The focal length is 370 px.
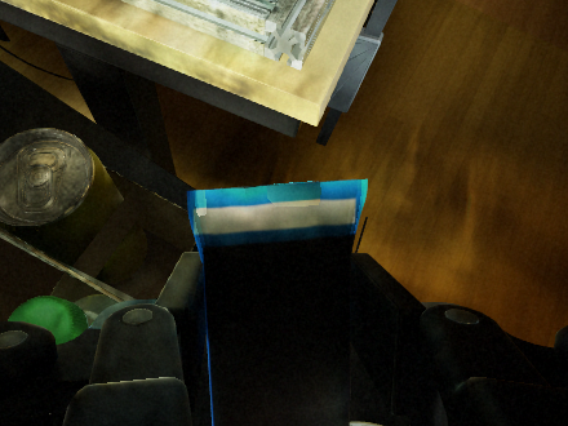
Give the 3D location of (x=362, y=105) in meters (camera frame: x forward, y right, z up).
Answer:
(1.341, 0.267, 0.382)

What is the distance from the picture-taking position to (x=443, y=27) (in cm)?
154.0

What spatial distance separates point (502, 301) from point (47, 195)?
1.262m

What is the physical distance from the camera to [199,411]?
10.90 inches

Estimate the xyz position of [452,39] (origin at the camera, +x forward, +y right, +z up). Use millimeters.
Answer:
(1523, 649, 682)

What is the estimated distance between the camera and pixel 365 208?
1197 millimetres

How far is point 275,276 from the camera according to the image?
0.094 metres

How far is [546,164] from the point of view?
1.365 m

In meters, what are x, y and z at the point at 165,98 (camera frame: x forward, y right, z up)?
(1.227, -0.409, 0.393)

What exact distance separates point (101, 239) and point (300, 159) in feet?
3.449

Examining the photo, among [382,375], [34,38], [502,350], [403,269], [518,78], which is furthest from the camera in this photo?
[518,78]

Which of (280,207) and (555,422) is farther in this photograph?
(280,207)

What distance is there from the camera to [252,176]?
1175mm

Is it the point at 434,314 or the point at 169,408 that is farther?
the point at 434,314

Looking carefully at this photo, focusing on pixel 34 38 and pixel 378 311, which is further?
pixel 34 38

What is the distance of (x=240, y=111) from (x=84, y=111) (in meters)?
0.998

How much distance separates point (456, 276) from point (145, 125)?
995mm

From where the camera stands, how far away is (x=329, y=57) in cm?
36.4

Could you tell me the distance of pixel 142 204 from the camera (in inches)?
9.45

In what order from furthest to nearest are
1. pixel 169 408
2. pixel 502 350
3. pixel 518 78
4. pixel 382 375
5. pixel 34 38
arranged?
pixel 518 78
pixel 34 38
pixel 382 375
pixel 502 350
pixel 169 408

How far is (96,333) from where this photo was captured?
64 mm

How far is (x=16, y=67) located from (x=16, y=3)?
108.1cm

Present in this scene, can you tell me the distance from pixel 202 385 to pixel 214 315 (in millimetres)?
221
